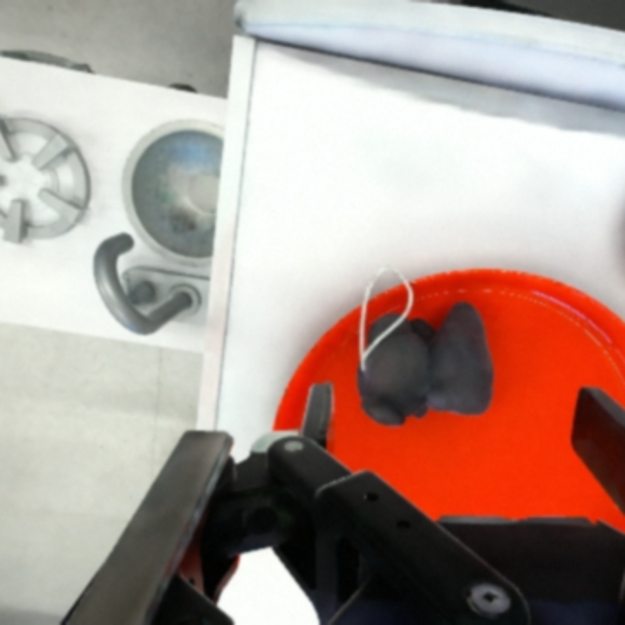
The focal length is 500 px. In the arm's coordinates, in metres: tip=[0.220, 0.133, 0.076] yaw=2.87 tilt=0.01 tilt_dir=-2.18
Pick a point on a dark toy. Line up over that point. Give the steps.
Dark toy: pixel (396, 382)
Going straight down, the gripper lands at: (436, 370)
Gap right in the picture ≈ -0.016 m
Gap up in the picture ≈ -0.001 m
Picture right, in the arm's axes = (cos(yaw), sin(yaw)) = (cos(2.87), sin(2.87)) = (-0.963, 0.268)
Picture up, in the arm's axes = (-sin(yaw), cos(yaw)) = (-0.268, -0.963)
Move = gap right · picture right + gap up · picture up = -0.016 · (-0.963, 0.268) + (-0.001) · (-0.268, -0.963) = (0.016, -0.003) m
Goal = tip + move = (0.220, 0.133) + (0.016, -0.003) = (0.236, 0.130) m
Distance to move = √(0.016² + (-0.003)²) = 0.016 m
Lined up to begin with (within 0.02 m)? 0.016 < 0.02, so yes
